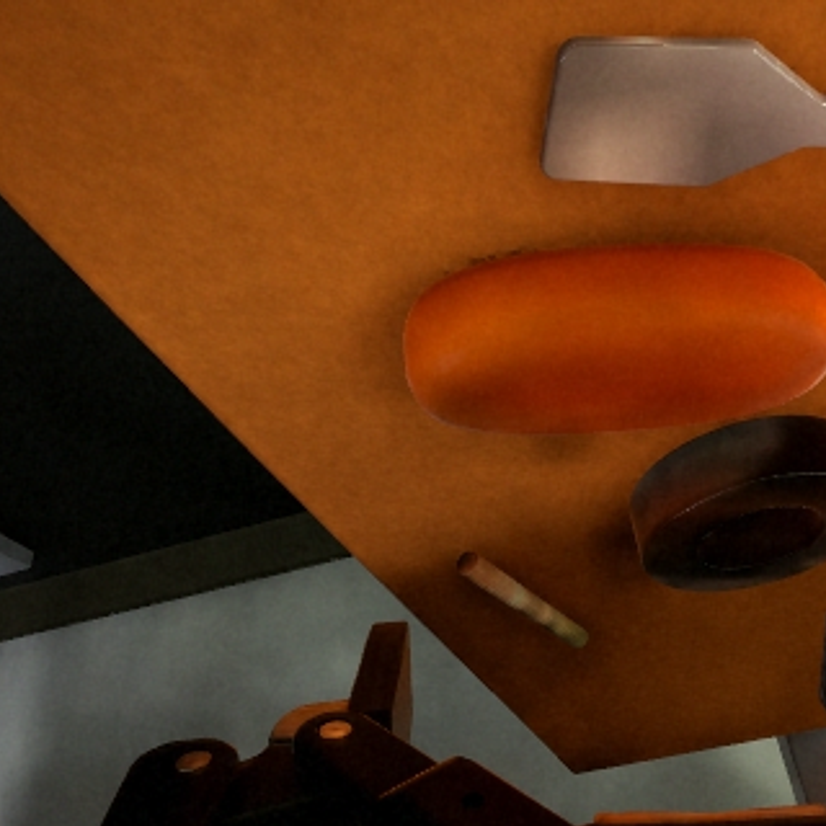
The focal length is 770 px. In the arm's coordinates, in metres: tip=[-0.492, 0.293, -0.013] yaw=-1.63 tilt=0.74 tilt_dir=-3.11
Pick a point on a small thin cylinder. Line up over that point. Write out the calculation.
Small thin cylinder: at (473, 569)
Going straight down, the gripper lands at: (568, 443)
Error right in the image ≈ -0.026 m
Error up in the image ≈ -0.051 m
Image right, in the arm's axes = (cos(yaw), sin(yaw)) = (cos(-1.63), sin(-1.63)) = (-0.059, -0.998)
Image up, in the arm's axes = (-sin(yaw), cos(yaw)) = (0.998, -0.059)
Move = error right * image right + error up * image up = -0.026 * (-0.059, -0.998) + (-0.051) * (0.998, -0.059) = (-0.049, 0.029) m
Target = tip + move = (-0.492, 0.293) + (-0.049, 0.029) = (-0.541, 0.322) m
Distance to move = sqrt((-0.049)^2 + 0.029^2) = 0.057 m
Lined up already (within 0.02 m)? 0.057 >= 0.02, so no
